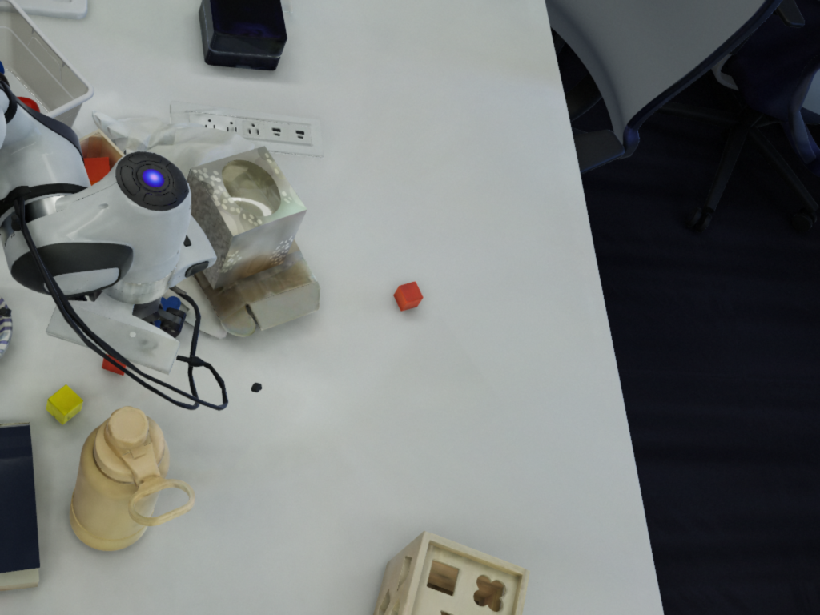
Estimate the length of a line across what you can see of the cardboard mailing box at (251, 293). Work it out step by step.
Actual size ~ 14.7 cm
Opposite edges: (213, 307), (312, 271)
Size in pixels = sqrt((312 - 213)**2 + (307 - 271)**2) = 105 px
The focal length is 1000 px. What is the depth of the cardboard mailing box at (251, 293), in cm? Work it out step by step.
Distance = focal length * actual size / size in pixels = 1000 * 14.7 / 105 = 140.0 cm
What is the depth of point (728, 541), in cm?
238.7
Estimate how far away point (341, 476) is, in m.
1.323
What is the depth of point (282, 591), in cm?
122.5
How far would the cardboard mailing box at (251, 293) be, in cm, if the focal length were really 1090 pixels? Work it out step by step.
Distance = focal length * actual size / size in pixels = 1090 * 14.7 / 105 = 152.6 cm
